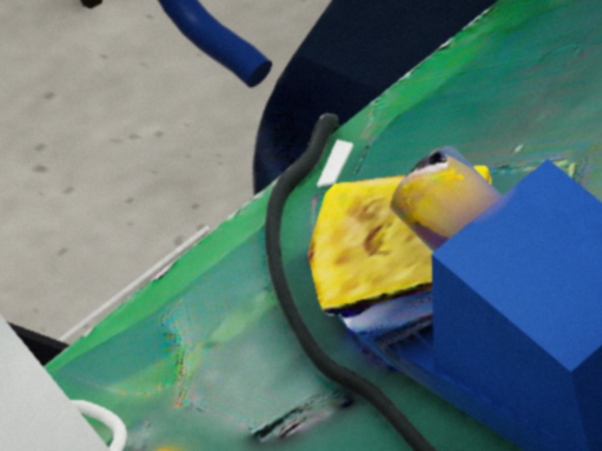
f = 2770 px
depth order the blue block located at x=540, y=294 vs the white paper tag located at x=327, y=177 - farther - The white paper tag.
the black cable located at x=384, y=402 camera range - 38 inches.
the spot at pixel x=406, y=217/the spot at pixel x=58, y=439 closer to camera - The spot at pixel x=58, y=439.
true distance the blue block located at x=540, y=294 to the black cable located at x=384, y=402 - 3 inches.
